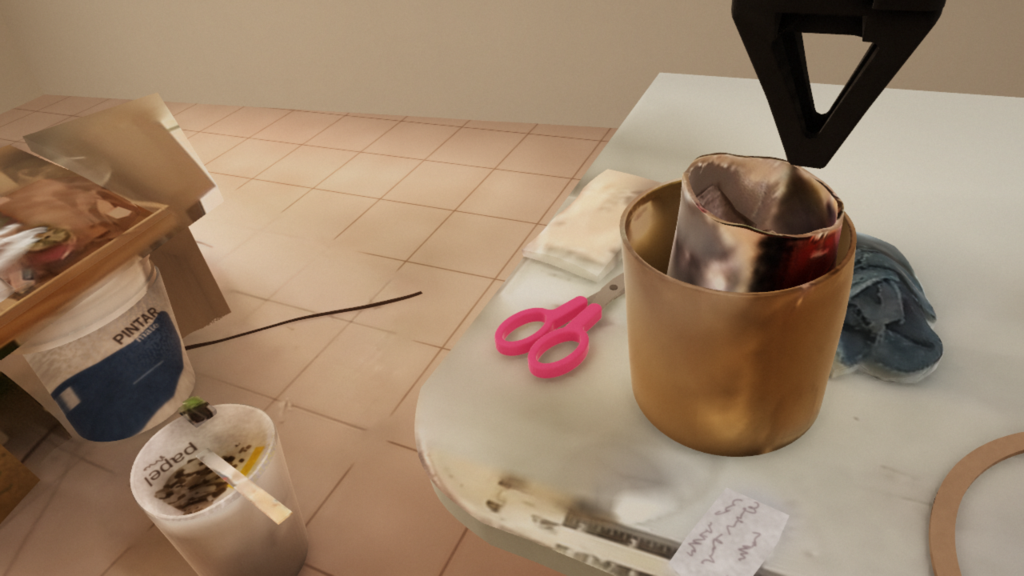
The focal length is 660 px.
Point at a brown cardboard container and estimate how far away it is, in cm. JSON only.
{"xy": [779, 372], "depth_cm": 31.3}
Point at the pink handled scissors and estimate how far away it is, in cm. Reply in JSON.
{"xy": [587, 318], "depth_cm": 43.5}
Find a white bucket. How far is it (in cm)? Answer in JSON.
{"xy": [217, 509], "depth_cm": 102.2}
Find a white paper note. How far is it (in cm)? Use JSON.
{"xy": [726, 538], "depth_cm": 31.2}
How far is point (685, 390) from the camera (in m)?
0.332
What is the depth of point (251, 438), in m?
1.224
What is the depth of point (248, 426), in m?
1.210
